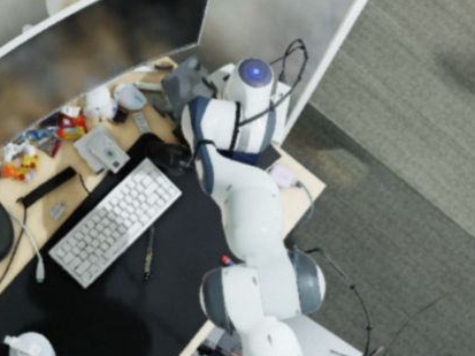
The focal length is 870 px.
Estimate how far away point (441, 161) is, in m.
3.086
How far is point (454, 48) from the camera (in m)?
3.171
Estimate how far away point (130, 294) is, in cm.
203.3
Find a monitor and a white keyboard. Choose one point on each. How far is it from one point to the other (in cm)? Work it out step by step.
Monitor: pixel (125, 24), depth ≈ 178.2 cm
White keyboard: pixel (99, 235), depth ≈ 200.7 cm
Offset in the image plane ≈ 42.8 cm
Depth offset = 200.7 - 178.2 = 22.5 cm
Straight-line distance = √(offset in the image plane² + depth offset²) = √(42.8² + 22.5²) = 48.4 cm
